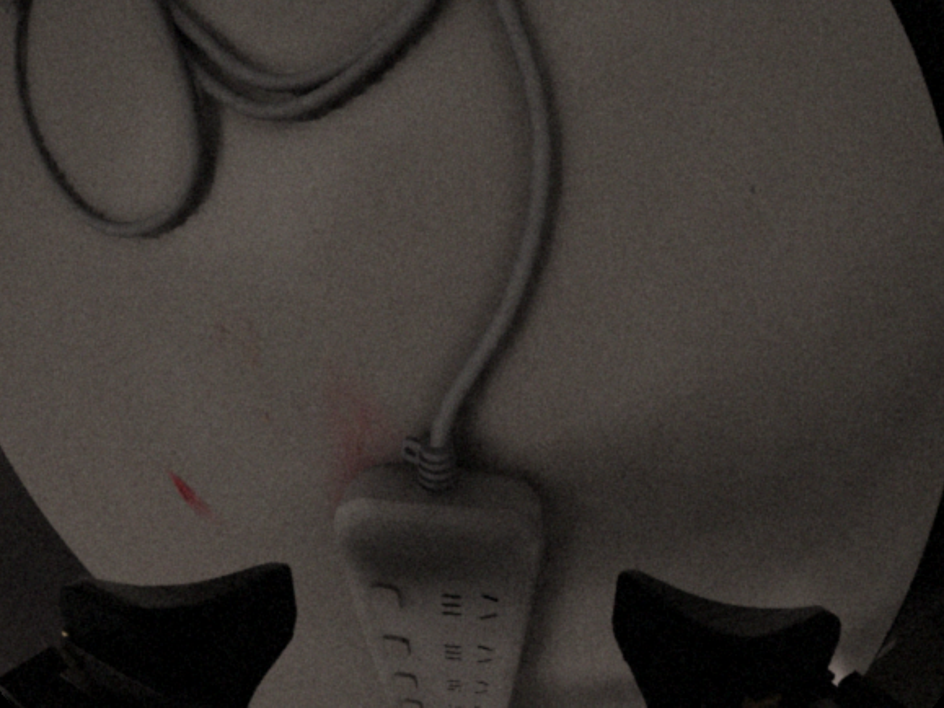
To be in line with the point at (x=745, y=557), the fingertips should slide 5.6 inches right.
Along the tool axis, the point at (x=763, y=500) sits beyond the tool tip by 1.5 inches.
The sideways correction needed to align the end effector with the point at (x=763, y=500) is 5.4 inches right.
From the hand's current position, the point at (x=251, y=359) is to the left.
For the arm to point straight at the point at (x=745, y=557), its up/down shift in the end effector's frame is 1.1 inches down.
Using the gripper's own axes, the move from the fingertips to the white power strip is 0.2 inches left, 0.8 inches up and 0.5 inches forward.
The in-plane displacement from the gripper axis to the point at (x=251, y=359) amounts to 2.9 inches left and 2.9 inches up.
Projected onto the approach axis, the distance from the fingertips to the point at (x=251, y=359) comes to 1.0 inches.
